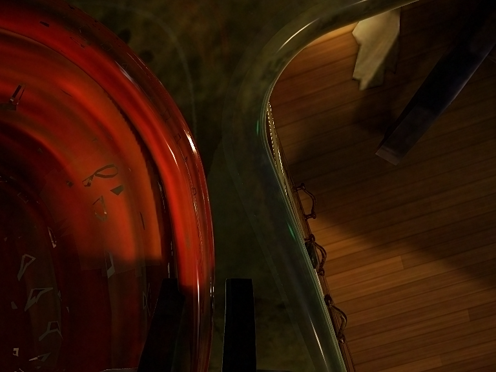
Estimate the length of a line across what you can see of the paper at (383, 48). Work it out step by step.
Physical size ≈ 10.2 cm
Endpoints: (358, 48), (399, 49)
Apparent size = √((399 - 358)² + (49 - 48)²) = 41 px
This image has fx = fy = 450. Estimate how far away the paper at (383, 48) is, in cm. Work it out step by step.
Depth = focal length × physical size / apparent size = 450 × 10.2 / 41 = 112.0 cm
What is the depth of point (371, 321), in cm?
148.7
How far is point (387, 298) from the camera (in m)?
1.448
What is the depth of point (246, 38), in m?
0.217
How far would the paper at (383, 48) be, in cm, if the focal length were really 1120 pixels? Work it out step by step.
Depth = focal length × physical size / apparent size = 1120 × 10.2 / 41 = 278.6 cm
